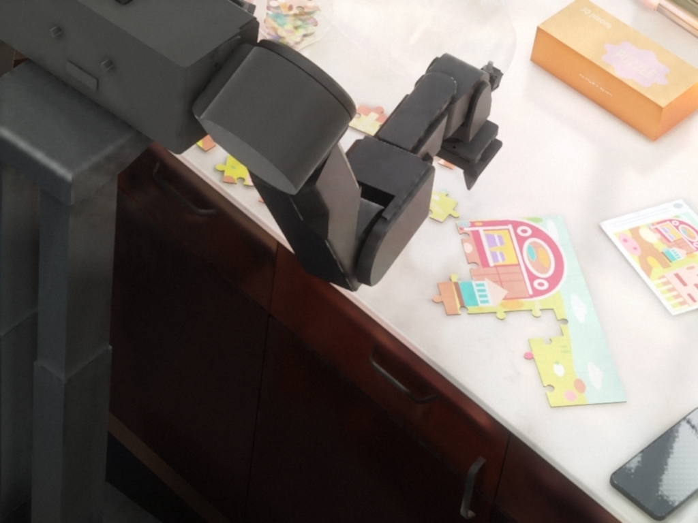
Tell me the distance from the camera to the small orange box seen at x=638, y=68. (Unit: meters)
3.21 metres.
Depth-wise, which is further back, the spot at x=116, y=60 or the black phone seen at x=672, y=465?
The black phone seen at x=672, y=465.
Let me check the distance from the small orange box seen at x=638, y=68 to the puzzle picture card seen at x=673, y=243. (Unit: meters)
0.28 metres.
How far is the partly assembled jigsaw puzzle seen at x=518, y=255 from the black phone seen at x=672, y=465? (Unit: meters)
0.37 metres.
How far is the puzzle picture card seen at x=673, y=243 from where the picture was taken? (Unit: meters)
3.08 metres.
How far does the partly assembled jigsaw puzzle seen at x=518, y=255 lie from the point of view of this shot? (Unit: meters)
3.03 metres.
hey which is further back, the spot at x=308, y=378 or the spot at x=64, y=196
The spot at x=308, y=378.
